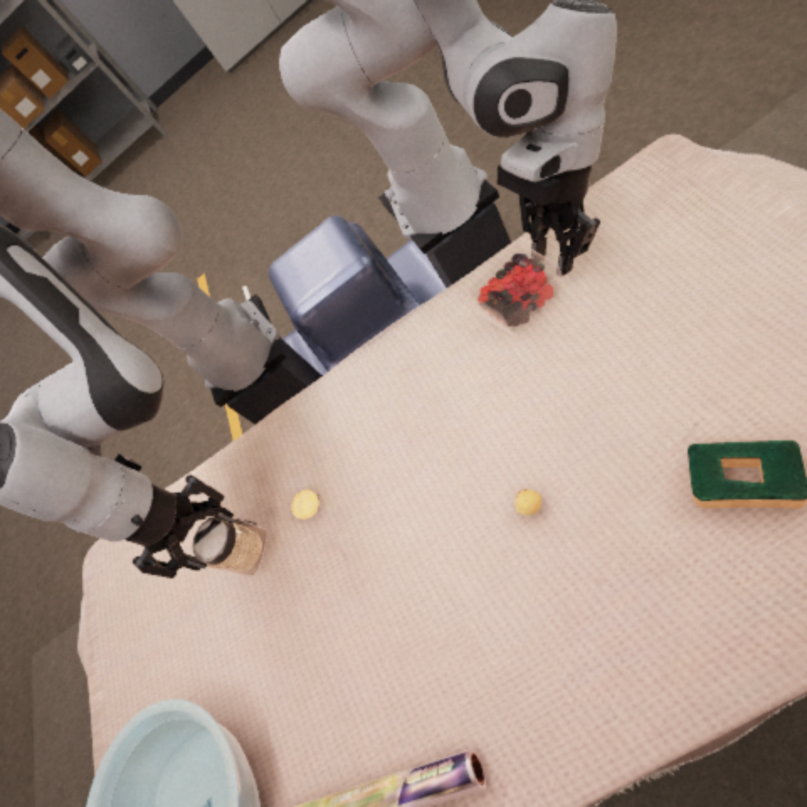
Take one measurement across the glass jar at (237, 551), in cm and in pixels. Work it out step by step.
Physical size ~ 7.7 cm
Edges: (232, 573), (245, 519)
Size in pixels = sqrt((245 - 232)**2 + (573 - 519)**2) = 56 px
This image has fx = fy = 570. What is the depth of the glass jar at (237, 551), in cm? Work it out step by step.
Depth = focal length * physical size / size in pixels = 570 * 7.7 / 56 = 78.4 cm
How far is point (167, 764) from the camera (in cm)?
82.8
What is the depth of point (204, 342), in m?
1.02
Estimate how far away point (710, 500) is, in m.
0.63
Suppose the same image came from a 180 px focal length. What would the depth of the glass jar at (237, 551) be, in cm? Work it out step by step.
Depth = focal length * physical size / size in pixels = 180 * 7.7 / 56 = 24.8 cm
